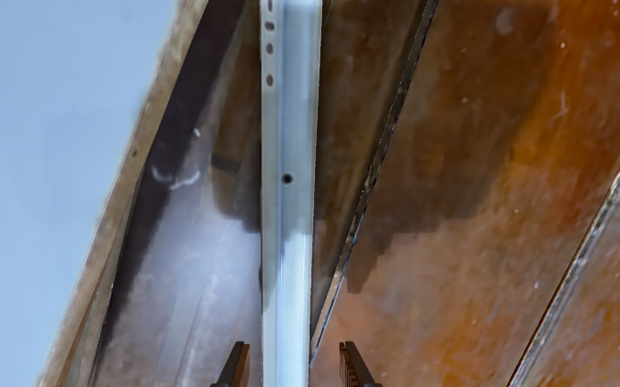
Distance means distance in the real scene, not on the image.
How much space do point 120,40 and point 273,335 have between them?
169mm

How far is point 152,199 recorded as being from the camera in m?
0.166

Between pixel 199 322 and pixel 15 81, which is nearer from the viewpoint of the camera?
pixel 15 81

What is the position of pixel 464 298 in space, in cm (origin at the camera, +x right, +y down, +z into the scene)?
(9.1, 6.2, 19.6)

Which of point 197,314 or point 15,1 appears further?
point 197,314

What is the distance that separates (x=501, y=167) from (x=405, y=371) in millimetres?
138

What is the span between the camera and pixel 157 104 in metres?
0.086

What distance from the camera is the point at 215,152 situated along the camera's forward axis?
0.161 metres

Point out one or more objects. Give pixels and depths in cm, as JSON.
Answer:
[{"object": "white drawer slide", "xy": [291, 241], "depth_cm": 17.2}]

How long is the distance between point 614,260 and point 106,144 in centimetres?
26.4

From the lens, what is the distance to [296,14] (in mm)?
141

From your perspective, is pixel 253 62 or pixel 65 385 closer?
pixel 253 62

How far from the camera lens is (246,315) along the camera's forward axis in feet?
0.622

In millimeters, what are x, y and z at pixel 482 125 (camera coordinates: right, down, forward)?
(90, -37, 168)

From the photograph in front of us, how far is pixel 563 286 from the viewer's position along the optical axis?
7.90 inches

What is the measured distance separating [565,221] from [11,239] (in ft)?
0.832

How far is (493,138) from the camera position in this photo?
17.0 centimetres

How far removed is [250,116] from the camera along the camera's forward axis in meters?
0.158
